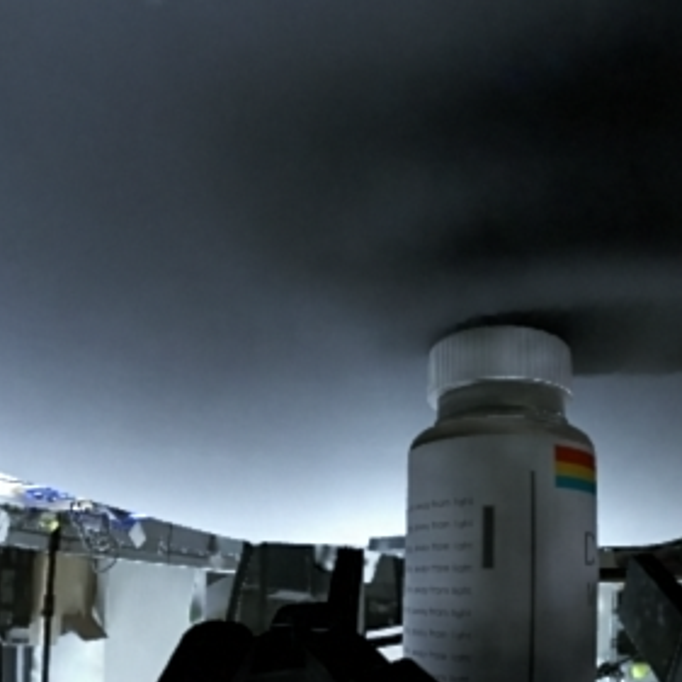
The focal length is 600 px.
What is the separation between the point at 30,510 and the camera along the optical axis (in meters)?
1.607

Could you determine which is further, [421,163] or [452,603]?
[452,603]

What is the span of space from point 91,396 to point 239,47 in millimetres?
184

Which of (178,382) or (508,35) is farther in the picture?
(178,382)

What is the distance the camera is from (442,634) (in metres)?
0.120

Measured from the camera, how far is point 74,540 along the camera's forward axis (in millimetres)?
1746

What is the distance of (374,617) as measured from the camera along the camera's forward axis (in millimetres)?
1583

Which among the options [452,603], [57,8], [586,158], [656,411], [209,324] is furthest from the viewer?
[656,411]

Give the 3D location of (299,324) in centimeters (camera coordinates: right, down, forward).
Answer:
(-1.1, -0.4, 15.8)

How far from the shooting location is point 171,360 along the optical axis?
18.6 centimetres

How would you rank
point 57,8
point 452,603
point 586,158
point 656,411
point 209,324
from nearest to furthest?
point 57,8 → point 586,158 → point 452,603 → point 209,324 → point 656,411

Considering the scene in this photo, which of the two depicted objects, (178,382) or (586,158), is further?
(178,382)

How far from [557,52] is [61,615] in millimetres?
2038

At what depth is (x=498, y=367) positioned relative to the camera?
143 millimetres

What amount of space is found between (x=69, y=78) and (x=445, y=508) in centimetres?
11.3

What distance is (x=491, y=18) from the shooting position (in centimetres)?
6.7

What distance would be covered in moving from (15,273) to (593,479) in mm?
150

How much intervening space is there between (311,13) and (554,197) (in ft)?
0.175

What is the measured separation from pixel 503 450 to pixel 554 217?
54 millimetres

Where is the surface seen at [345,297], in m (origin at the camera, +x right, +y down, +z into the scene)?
(0.001, -0.010, 0.142)

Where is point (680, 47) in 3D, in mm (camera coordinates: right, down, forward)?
(43, -41, 65)

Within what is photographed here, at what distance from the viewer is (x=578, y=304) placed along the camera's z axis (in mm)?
135

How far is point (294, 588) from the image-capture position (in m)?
1.576
